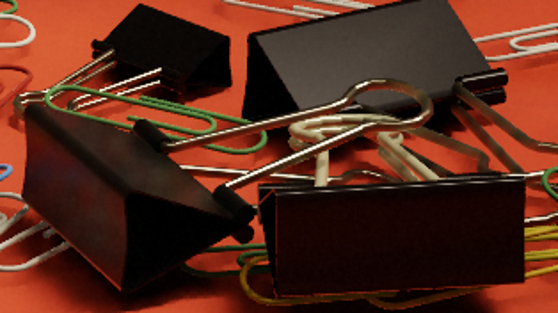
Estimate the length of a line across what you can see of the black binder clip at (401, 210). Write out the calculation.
Physical size ≈ 3.5 cm
Opposite edges: (257, 218), (525, 204)
Size in the image = √((525 - 257)² + (218 - 204)²) = 268 px
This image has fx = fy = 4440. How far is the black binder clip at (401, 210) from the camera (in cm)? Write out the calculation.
Distance from the camera = focal length · physical size / size in the image = 4440 · 3.5 / 268 = 58.0 cm
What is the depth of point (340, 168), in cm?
59.9
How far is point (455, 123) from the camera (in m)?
0.612
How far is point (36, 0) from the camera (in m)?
0.657
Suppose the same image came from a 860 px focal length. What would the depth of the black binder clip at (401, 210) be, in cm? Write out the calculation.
Distance from the camera = focal length · physical size / size in the image = 860 · 3.5 / 268 = 11.2 cm
